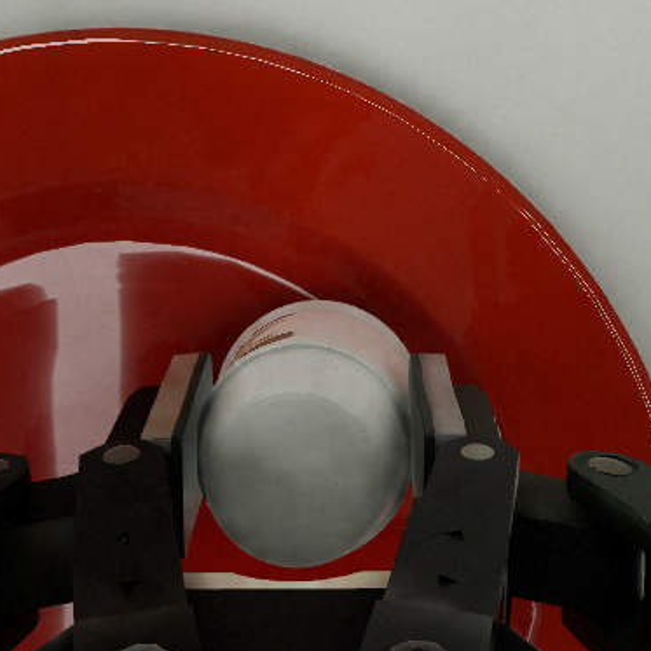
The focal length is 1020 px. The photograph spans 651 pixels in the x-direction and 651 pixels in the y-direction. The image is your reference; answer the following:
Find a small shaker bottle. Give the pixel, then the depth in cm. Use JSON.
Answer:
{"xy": [365, 358], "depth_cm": 17.8}

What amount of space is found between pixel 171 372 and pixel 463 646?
95 mm

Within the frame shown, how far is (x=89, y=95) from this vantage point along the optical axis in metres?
0.219

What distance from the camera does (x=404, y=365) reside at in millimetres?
217

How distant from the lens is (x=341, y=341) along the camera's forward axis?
18.7 cm

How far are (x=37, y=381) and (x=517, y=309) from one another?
114 mm

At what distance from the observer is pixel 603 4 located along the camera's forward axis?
0.776 ft

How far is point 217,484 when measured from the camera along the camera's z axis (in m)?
0.160

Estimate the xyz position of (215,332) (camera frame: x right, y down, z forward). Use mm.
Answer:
(-26, 1, 244)

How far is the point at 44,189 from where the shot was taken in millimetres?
230

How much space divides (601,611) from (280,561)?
1.89 inches

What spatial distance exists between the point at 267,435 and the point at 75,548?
0.139ft

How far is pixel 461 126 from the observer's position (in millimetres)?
240

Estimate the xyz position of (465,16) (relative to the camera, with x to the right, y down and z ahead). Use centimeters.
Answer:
(3.3, -7.4, 23.7)

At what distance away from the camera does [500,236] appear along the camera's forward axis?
22.2cm

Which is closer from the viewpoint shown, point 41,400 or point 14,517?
point 14,517
